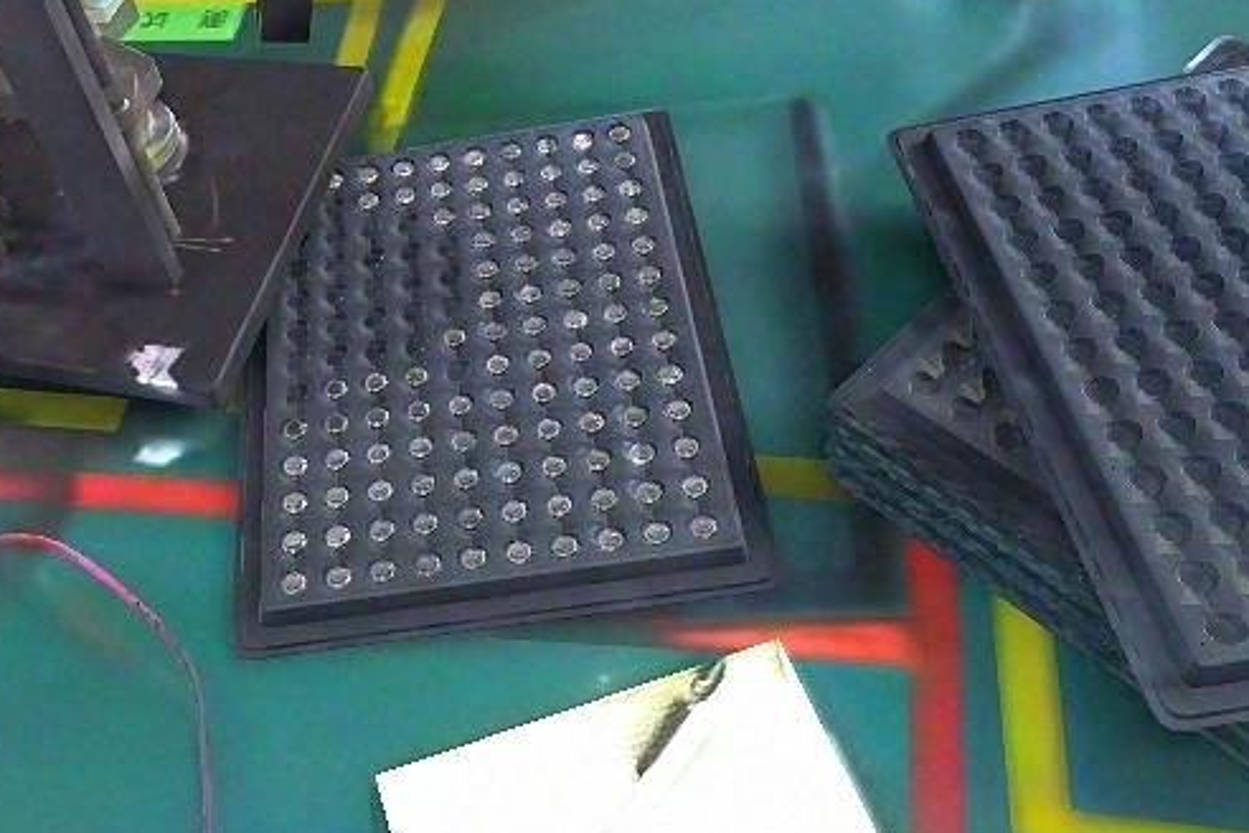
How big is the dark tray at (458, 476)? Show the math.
Actual span ≈ 21.9 cm
Edges: (241, 412), (726, 347)
Apparent span = √((726 − 241)² + (412 − 347)²) = 489 px
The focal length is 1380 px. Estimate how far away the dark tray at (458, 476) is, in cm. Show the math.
Distance = focal length × actual span / apparent span = 1380 × 21.9 / 489 = 61.8 cm
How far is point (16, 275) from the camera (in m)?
0.67
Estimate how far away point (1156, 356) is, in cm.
50.2
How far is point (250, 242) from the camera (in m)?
0.66
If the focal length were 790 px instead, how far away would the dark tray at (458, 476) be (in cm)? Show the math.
Distance = focal length × actual span / apparent span = 790 × 21.9 / 489 = 35.4 cm
